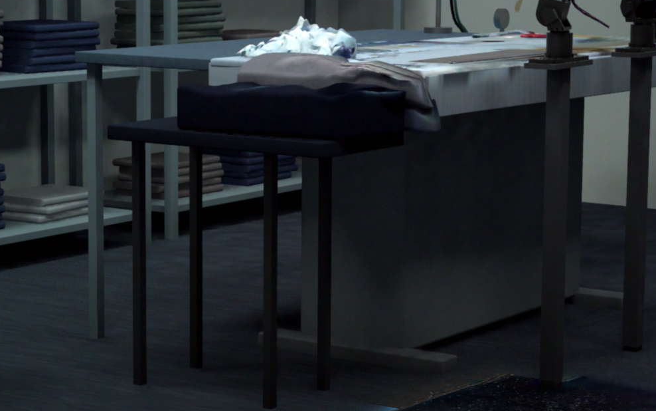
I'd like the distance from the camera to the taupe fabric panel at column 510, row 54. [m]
Roughly 5.00 meters.
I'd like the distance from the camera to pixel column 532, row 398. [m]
Roughly 4.57 meters.
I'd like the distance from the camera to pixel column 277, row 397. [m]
Roughly 4.56 meters.
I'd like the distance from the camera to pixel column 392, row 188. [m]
Roughly 4.88 meters.
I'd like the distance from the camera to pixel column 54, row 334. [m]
Roughly 5.24 meters.
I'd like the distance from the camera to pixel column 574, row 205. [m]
Roughly 5.65 meters.
